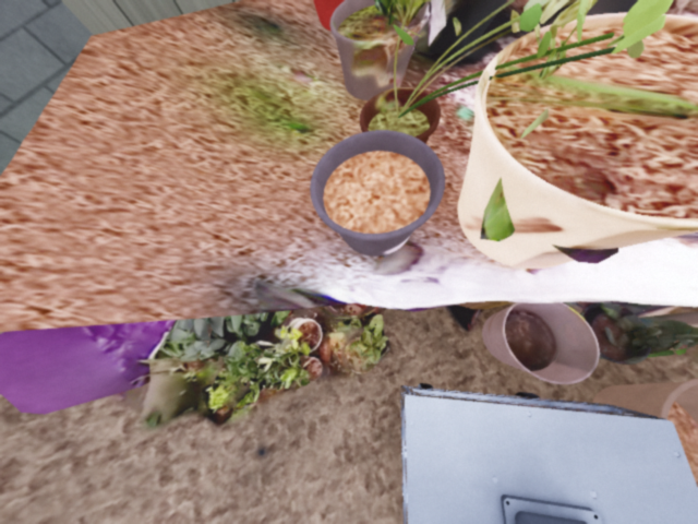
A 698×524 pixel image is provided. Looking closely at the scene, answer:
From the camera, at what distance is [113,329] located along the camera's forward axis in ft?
2.909

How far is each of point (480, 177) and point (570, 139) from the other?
0.175ft

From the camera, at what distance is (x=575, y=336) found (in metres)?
0.749

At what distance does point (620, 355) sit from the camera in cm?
70.9

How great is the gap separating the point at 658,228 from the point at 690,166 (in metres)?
0.044

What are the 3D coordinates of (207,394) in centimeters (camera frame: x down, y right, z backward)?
(57.3, -61.0, -94.3)

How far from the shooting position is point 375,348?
819 millimetres

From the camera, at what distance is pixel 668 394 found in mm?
585

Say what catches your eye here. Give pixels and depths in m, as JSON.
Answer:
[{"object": "herb pot", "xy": [421, 114], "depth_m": 0.289}, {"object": "small pinkish-grey pot", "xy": [554, 346], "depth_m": 0.819}, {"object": "dark plant", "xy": [609, 321], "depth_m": 0.745}, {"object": "dark grey pot", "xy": [358, 185], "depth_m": 0.236}, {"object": "herbs", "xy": [286, 366], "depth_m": 0.872}, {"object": "leafy green plant", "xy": [357, 361], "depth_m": 0.948}]

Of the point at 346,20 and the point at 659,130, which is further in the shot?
the point at 346,20

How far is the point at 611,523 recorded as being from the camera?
43.4 centimetres

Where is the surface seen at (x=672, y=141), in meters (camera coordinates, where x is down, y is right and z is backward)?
(-0.069, 0.185, -0.125)

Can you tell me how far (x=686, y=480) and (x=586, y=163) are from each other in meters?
0.797

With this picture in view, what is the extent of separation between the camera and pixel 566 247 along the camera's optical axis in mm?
169

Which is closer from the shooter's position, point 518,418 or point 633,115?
point 633,115

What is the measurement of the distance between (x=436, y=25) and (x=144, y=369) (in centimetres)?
133.4

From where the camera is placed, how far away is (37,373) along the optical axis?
0.854 metres

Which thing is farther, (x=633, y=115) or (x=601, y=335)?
(x=601, y=335)
